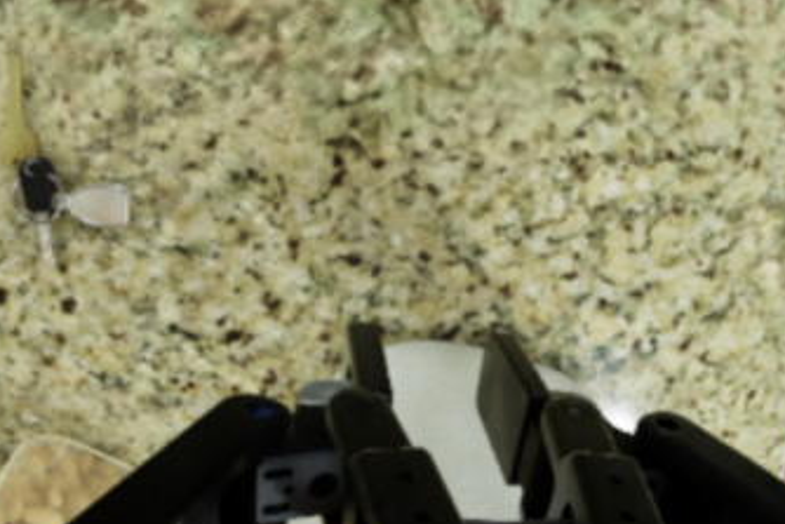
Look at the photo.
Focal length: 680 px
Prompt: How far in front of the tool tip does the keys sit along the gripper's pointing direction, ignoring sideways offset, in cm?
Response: Roughly 15.2 cm ahead of the tips.

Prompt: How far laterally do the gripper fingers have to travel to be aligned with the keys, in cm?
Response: Looks like 13.1 cm left.

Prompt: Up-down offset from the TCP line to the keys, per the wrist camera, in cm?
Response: Jog 1.1 cm up.

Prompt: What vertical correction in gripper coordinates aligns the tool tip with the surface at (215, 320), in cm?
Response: For the arm to point straight at the surface at (215, 320), its up/down shift in the end effector's frame is 5.4 cm down.

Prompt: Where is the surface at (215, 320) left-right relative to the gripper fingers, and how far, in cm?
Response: For the surface at (215, 320): 7.9 cm left.

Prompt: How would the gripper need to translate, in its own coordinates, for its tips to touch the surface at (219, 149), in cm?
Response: About 7.1 cm left, 3.2 cm up and 15.2 cm forward.

